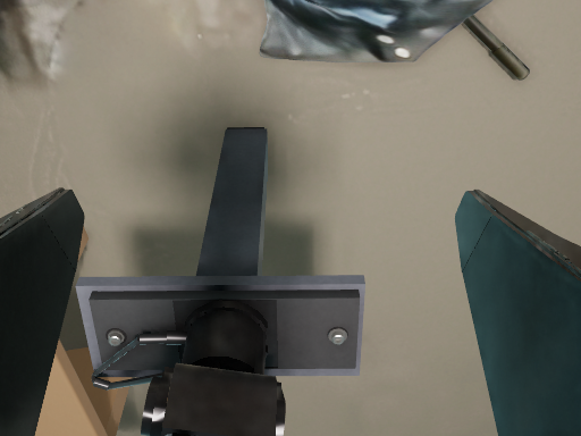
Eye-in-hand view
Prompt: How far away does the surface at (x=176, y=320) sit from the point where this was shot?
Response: 51.7 centimeters

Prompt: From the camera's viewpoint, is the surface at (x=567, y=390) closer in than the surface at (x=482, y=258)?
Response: yes

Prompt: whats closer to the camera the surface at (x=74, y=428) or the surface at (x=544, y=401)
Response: the surface at (x=544, y=401)

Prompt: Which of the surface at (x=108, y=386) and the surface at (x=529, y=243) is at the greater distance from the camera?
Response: the surface at (x=108, y=386)

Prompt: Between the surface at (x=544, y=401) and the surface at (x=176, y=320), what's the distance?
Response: 43.3 centimeters

